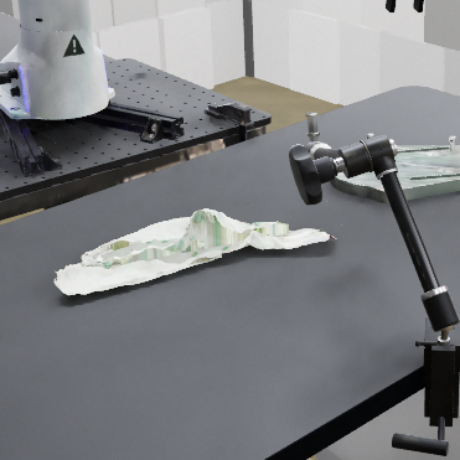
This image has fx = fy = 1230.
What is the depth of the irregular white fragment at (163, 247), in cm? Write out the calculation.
Real size ≈ 31.3 cm
Edge pixels: (54, 272), (278, 221)
Size in the image = √((278 − 54)² + (272 − 221)²) = 230 px
Depth = focal length × real size / size in the image = 1230 × 31.3 / 230 = 167.4 cm
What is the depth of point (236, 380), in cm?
139.2
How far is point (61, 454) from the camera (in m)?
1.259
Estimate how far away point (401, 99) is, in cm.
227.8
